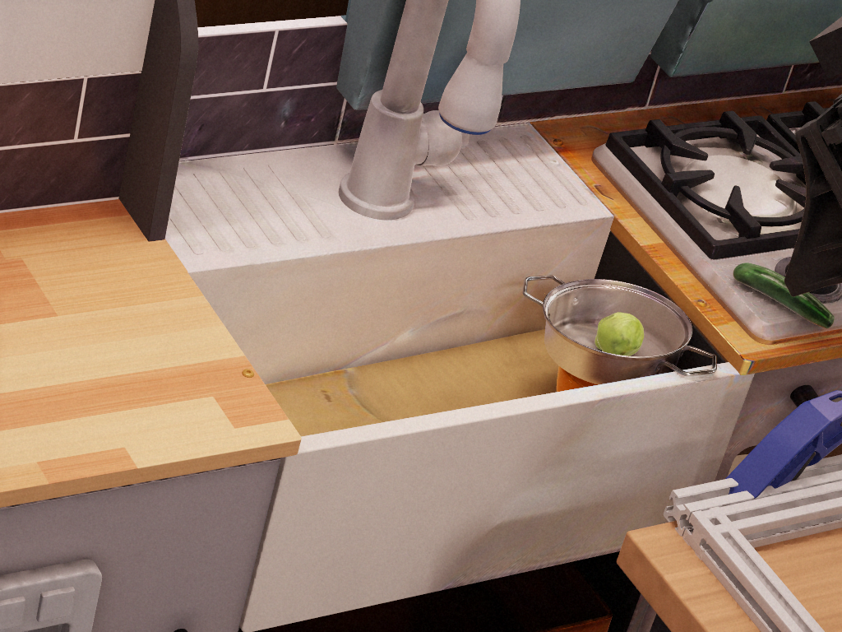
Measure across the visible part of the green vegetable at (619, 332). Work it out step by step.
Real size ≈ 3.0 cm
Opposite edges: (597, 328), (643, 338)
Size in pixels = √((643 − 597)² + (338 − 328)²) = 47 px
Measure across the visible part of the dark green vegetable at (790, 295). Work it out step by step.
Real size ≈ 7.3 cm
Opposite edges: (737, 265), (834, 320)
Size in pixels = √((834 − 737)² + (320 − 265)²) = 112 px
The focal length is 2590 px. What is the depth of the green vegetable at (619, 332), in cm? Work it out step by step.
Distance = focal length × real size / size in pixels = 2590 × 3.0 / 47 = 165.3 cm
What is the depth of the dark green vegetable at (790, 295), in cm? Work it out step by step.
Distance = focal length × real size / size in pixels = 2590 × 7.3 / 112 = 168.8 cm
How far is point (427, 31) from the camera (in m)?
1.623
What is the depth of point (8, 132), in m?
1.566
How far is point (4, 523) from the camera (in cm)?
142.3
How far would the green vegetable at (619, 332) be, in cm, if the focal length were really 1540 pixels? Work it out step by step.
Distance = focal length × real size / size in pixels = 1540 × 3.0 / 47 = 98.3 cm
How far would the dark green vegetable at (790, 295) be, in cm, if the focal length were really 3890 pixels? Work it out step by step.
Distance = focal length × real size / size in pixels = 3890 × 7.3 / 112 = 253.5 cm
